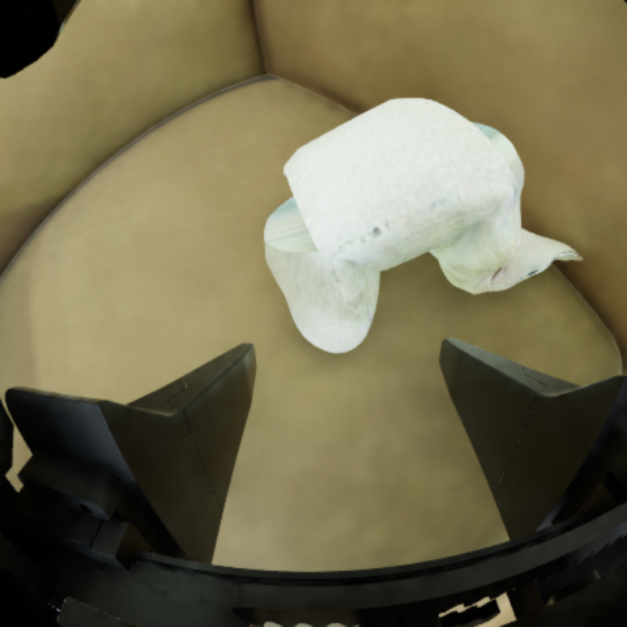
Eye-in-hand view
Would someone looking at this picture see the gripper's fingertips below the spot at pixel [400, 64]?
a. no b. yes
b
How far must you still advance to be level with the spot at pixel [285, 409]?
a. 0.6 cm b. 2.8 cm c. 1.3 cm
b
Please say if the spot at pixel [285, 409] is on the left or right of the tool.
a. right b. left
b
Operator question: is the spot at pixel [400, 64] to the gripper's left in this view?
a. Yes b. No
b
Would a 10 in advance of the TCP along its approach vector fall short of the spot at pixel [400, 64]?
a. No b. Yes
a
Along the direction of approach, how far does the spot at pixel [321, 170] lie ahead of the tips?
0.6 cm
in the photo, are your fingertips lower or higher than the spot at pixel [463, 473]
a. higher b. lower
a
